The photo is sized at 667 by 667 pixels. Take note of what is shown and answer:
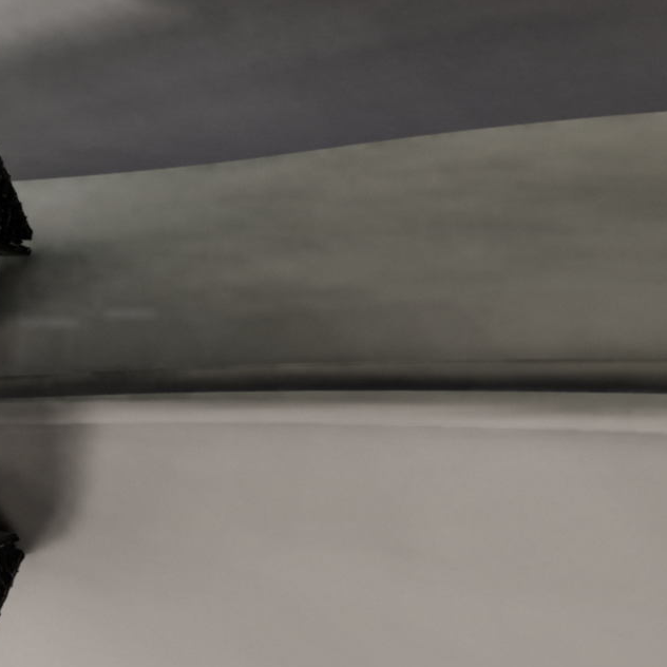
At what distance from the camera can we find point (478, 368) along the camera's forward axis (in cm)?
11.7

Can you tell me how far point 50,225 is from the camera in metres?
0.201

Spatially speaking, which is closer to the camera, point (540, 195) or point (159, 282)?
point (540, 195)

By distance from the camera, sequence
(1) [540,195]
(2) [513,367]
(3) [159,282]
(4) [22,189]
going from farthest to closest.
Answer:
(4) [22,189] → (3) [159,282] → (1) [540,195] → (2) [513,367]

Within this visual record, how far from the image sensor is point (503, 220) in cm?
13.4

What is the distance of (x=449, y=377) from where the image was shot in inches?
4.69

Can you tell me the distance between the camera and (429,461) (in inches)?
4.88

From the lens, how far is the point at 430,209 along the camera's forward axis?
143mm

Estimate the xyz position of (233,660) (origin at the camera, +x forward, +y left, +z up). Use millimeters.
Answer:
(173, 18, -58)

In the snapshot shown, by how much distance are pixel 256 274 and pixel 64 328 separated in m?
0.038

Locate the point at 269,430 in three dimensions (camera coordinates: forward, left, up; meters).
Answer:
(0.136, 0.009, -0.013)

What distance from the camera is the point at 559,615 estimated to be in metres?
0.125

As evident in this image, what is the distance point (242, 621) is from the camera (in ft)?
0.537

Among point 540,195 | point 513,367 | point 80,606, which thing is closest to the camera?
point 513,367

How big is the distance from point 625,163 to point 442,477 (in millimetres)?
52

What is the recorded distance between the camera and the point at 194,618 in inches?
6.73

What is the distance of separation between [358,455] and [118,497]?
1.95 inches

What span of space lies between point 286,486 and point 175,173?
0.103m

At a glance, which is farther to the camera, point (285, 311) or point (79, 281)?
point (79, 281)

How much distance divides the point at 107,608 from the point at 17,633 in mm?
40

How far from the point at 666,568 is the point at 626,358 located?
25 millimetres

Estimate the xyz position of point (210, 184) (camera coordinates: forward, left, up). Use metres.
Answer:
(0.193, 0.024, 0.029)

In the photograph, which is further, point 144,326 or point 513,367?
point 144,326
